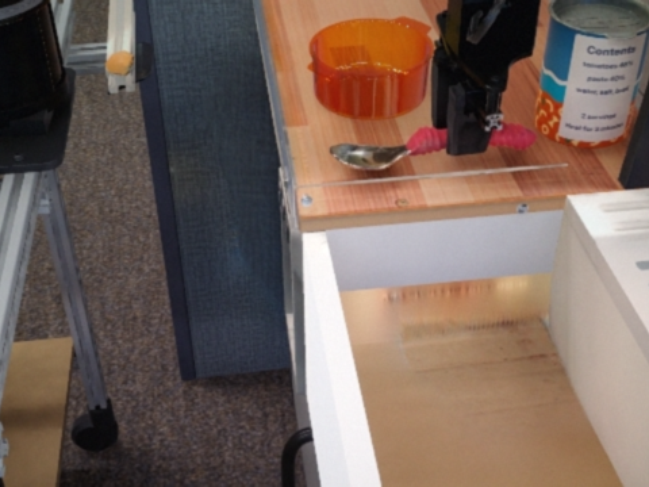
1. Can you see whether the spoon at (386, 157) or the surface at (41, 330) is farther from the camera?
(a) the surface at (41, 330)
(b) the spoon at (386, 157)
a
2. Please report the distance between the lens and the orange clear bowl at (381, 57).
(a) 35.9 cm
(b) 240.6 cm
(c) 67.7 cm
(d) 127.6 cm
c
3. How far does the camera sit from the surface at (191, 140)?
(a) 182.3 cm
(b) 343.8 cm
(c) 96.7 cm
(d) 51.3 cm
c
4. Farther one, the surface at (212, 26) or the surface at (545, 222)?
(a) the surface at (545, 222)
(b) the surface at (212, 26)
b
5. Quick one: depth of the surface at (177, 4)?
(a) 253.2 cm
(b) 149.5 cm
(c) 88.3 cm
c
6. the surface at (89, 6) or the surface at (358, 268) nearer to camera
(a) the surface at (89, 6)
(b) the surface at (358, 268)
b
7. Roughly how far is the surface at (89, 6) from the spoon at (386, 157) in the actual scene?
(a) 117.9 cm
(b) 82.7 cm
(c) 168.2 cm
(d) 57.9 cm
c
